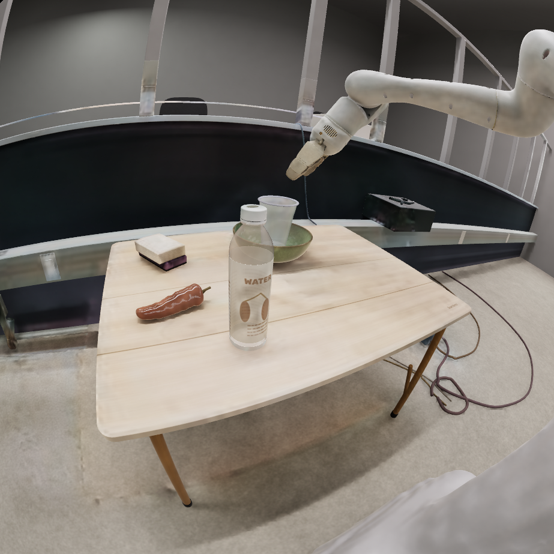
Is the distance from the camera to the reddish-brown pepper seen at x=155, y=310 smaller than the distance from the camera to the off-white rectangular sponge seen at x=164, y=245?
yes
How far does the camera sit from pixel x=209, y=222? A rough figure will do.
about 103 cm
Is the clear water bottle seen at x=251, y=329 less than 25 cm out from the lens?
no
